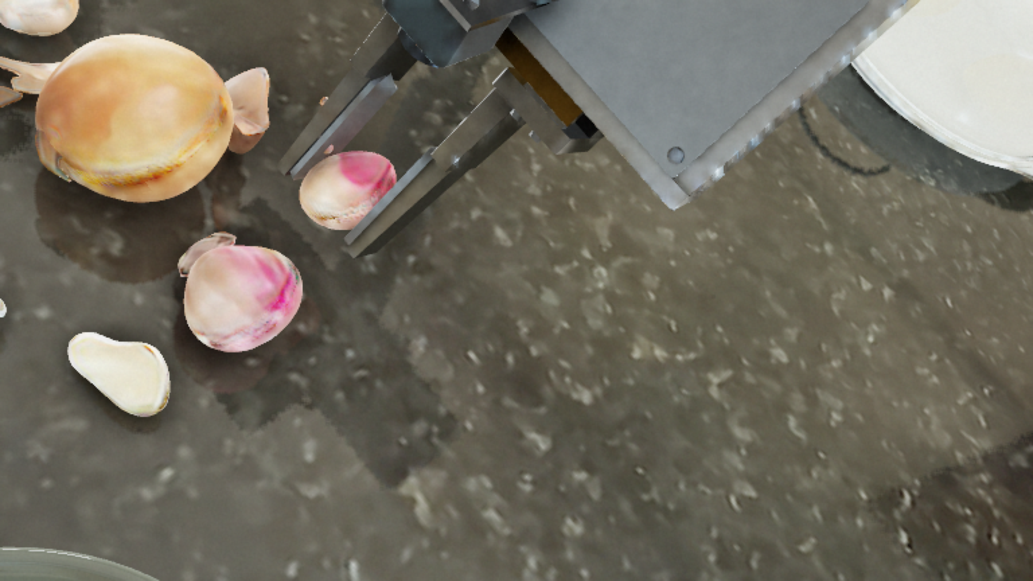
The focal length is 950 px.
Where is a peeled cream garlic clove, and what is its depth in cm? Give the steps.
Position in the image: (123, 367)
Opposite edges: (84, 332), (166, 403)
Size in the image = √((166 - 84)² + (403 - 332)²) = 108 px
Physical size ≈ 3.4 cm
Distance from the camera = focal length · physical size / size in the image = 950 · 3.4 / 108 = 29.9 cm
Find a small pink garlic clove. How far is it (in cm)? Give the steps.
Position in the image: (339, 180)
Opposite edges: (312, 218), (376, 154)
Size in the image = √((376 - 312)² + (218 - 154)²) = 91 px
Physical size ≈ 2.9 cm
Distance from the camera = focal length · physical size / size in the image = 950 · 2.9 / 91 = 30.3 cm
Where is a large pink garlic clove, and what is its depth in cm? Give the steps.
Position in the image: (262, 281)
Opposite edges: (214, 348), (253, 246)
Size in the image = √((253 - 214)² + (348 - 246)²) = 109 px
Physical size ≈ 3.4 cm
Distance from the camera = focal length · physical size / size in the image = 950 · 3.4 / 109 = 29.6 cm
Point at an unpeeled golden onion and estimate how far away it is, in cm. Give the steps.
Position in the image: (136, 92)
Opposite edges: (70, 181), (203, 60)
Size in the image = √((203 - 70)² + (181 - 60)²) = 180 px
Physical size ≈ 5.7 cm
Distance from the camera = focal length · physical size / size in the image = 950 · 5.7 / 180 = 30.1 cm
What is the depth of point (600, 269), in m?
0.40
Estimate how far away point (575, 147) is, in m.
0.27
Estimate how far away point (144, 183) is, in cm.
29.2
